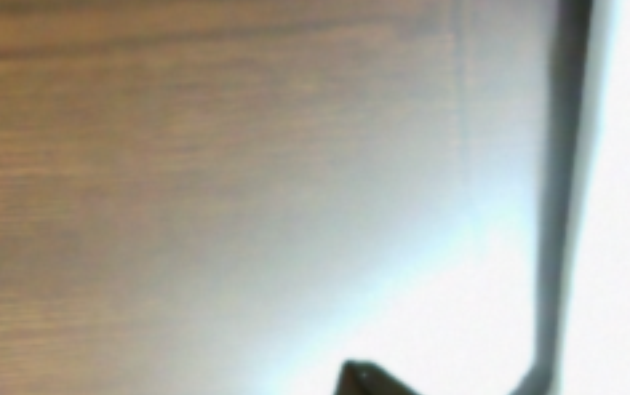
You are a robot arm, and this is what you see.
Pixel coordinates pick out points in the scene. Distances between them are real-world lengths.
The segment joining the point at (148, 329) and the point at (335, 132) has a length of 7.1 cm.
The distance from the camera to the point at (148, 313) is 19.7 cm.
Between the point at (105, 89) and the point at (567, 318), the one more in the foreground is the point at (105, 89).
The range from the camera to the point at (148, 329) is 19.9 cm.
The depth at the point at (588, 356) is 22.0 cm.
